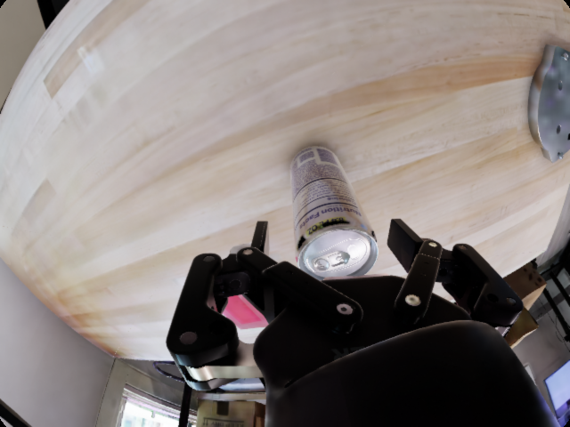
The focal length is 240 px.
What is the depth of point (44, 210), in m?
0.28
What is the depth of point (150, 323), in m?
0.46
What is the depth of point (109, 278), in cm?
37.1
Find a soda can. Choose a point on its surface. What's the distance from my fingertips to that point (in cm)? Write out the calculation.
Where the fingertips would meet: at (328, 224), depth ~ 17.2 cm
Soda can: at (340, 247), depth ~ 13.9 cm
Ahead = object depth - fingertip depth = 13.9 - 17.2 = -3.3 cm
Right of the fingertips ~ 0.1 cm
Down from the fingertips ~ 1.2 cm
Total distance = sqrt(ahead**2 + right**2 + down**2) = sqrt((-3.3)**2 + 0.1**2 + 1.2**2) = 3.5 cm
